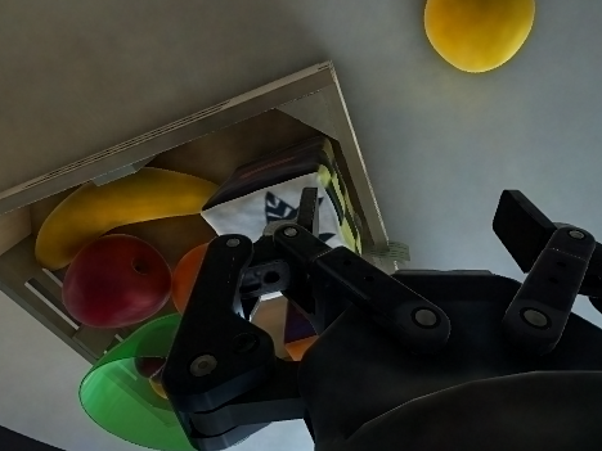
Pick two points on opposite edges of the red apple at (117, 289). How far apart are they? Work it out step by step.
True size ≈ 7.4 cm
Opposite edges: (117, 234), (117, 327)
Size in the image = 327 - 234 = 93 px
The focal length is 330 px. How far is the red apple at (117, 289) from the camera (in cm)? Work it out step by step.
Depth = focal length × true size / size in the image = 330 × 7.4 / 93 = 26.3 cm
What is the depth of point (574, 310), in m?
0.366
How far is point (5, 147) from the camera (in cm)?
25.5
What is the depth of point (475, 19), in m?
0.173
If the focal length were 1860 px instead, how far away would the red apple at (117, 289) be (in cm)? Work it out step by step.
Depth = focal length × true size / size in the image = 1860 × 7.4 / 93 = 148.0 cm
